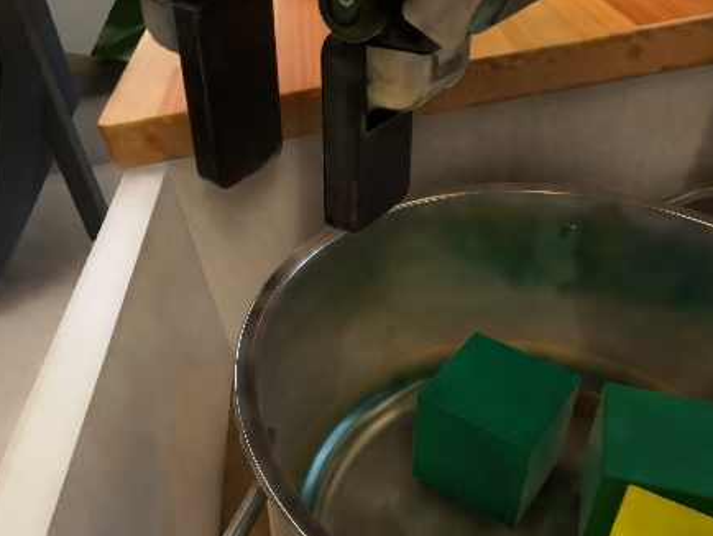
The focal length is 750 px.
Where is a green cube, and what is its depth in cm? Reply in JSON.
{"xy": [506, 392], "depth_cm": 17.6}
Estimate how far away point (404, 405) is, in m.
0.213
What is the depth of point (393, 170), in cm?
14.7
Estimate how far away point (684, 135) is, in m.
0.201
